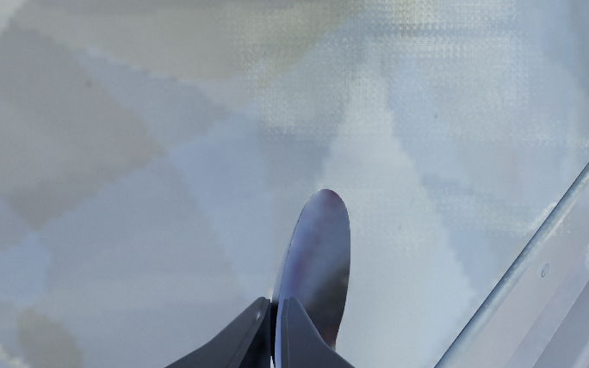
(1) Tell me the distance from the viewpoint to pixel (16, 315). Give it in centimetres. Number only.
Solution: 14.7
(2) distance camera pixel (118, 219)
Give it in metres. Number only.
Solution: 0.162
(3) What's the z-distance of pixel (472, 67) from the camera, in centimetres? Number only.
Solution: 26.8
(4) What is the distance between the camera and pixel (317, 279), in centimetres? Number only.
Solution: 13.6
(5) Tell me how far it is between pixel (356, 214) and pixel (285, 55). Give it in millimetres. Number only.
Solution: 76
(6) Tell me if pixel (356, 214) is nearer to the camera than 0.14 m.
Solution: nope
